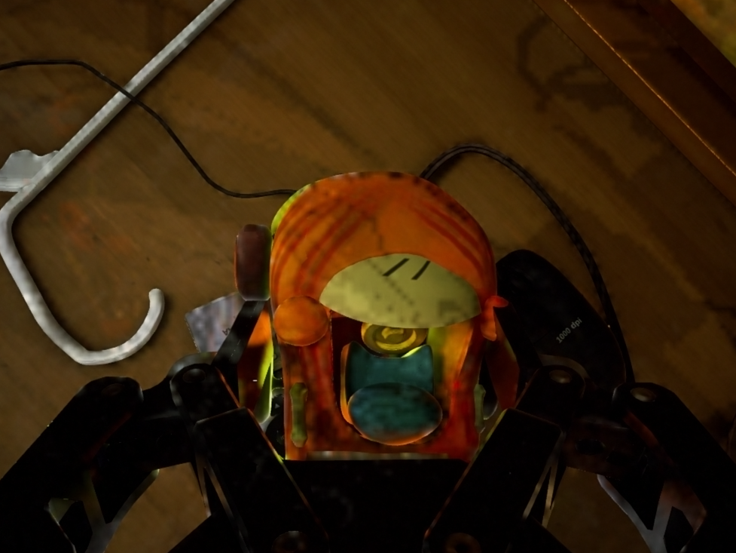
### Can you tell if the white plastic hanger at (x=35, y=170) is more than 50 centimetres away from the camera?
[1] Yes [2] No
[2]

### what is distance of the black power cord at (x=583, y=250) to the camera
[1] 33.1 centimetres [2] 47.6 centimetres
[1]

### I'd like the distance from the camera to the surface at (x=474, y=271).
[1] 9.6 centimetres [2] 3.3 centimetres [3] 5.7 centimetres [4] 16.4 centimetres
[4]

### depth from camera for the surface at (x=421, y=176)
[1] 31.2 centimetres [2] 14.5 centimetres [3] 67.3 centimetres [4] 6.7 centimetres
[1]

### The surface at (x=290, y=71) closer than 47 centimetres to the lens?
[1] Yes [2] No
[1]

